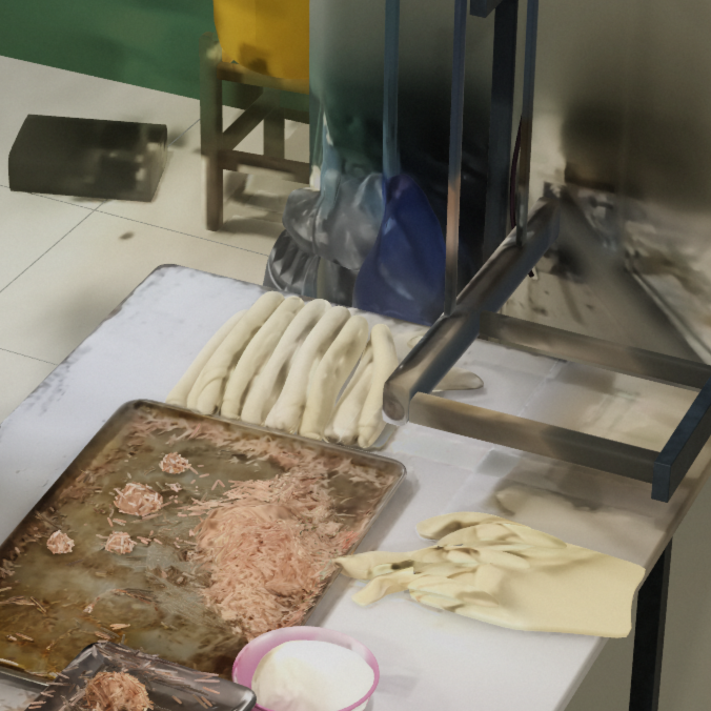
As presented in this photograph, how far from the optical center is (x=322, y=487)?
170.47 inches

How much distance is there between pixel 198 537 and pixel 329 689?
17.86 inches

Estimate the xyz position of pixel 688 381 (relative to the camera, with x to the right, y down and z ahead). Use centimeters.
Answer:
(46.3, 3.6, 433.7)

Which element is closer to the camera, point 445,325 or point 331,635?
point 331,635

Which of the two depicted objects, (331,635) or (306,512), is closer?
(331,635)

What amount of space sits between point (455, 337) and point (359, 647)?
2.024 feet

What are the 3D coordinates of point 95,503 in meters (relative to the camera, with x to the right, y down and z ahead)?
(-0.358, 0.203, 4.289)

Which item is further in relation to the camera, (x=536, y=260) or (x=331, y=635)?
(x=536, y=260)

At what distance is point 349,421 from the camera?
443.5 cm

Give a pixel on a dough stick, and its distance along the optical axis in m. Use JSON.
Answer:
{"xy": [296, 395], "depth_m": 4.444}

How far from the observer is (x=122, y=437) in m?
4.428

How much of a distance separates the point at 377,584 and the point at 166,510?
13.36 inches

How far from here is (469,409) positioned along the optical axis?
421.6cm

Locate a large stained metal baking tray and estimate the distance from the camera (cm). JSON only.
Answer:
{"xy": [74, 593], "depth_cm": 411.2}

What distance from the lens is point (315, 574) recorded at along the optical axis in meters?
4.140

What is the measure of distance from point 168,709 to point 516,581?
1.885ft

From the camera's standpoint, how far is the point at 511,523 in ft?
13.911

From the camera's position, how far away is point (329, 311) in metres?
4.619

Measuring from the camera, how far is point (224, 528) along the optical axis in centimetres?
418.6
